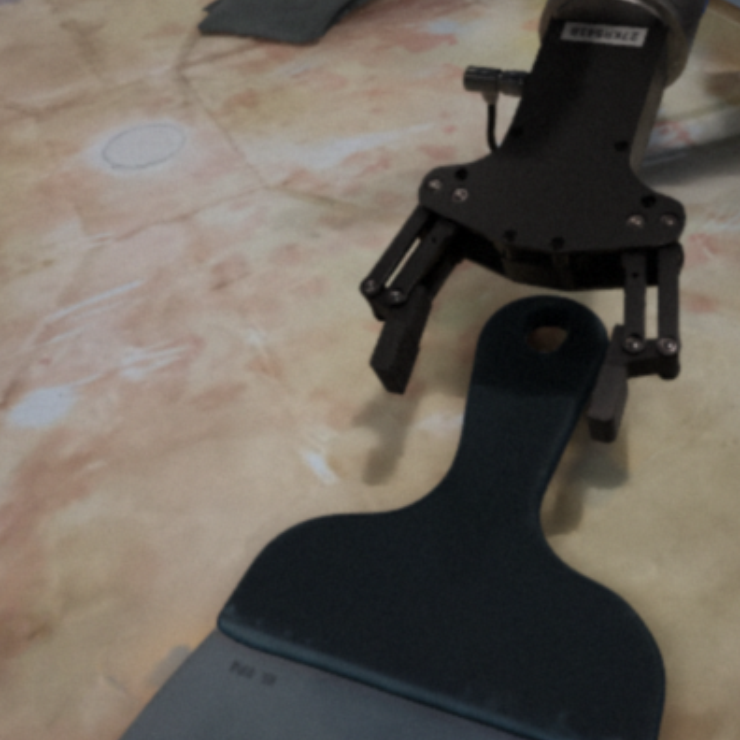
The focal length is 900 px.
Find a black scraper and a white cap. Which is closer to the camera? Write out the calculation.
Black scraper: pixel (445, 632), depth ~ 28.6 cm
White cap: pixel (139, 141), depth ~ 55.1 cm
Comparison: 28.6 < 55.1
Closer to the camera: black scraper
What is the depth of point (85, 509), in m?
0.346
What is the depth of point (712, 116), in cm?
51.2
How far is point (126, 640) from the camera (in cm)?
30.4
